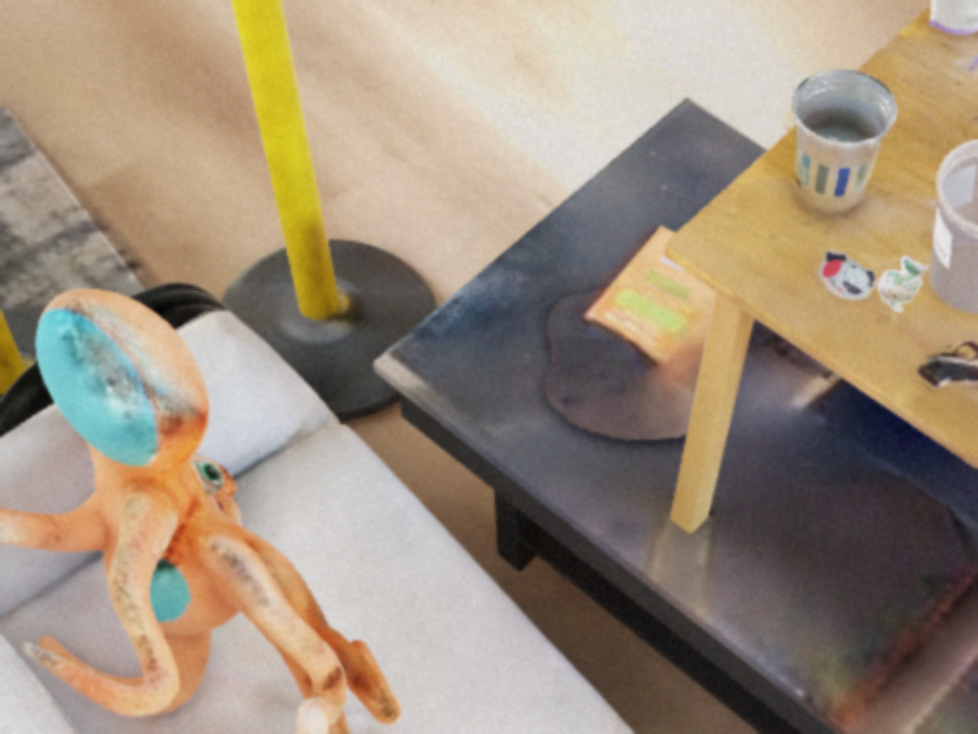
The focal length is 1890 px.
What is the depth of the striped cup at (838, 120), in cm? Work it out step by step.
Physical span: about 14.2 cm
Opposite edges: (803, 204), (859, 70)
Span in the image = sqrt((859 - 803)^2 + (204 - 70)^2) = 145 px
Distance from the camera = focal length * physical span / span in the image = 1890 * 14.2 / 145 = 185.1 cm
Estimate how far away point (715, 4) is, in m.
3.377
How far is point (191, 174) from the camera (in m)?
3.185
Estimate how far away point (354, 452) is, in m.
2.438
